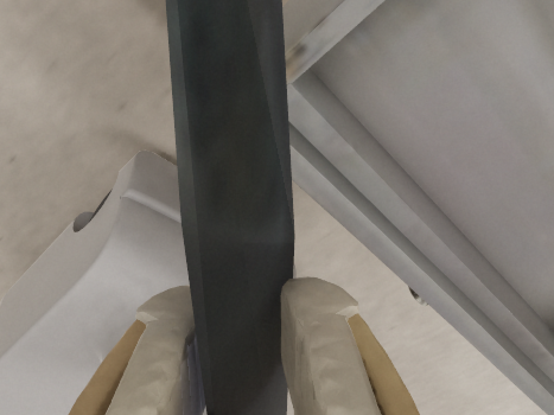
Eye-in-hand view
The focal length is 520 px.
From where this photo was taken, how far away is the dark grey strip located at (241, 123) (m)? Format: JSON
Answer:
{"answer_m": 0.075}
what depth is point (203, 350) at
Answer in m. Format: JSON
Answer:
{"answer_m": 0.089}
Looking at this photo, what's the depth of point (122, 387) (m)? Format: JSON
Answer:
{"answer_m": 0.088}
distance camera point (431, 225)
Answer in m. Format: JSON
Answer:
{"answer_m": 0.438}
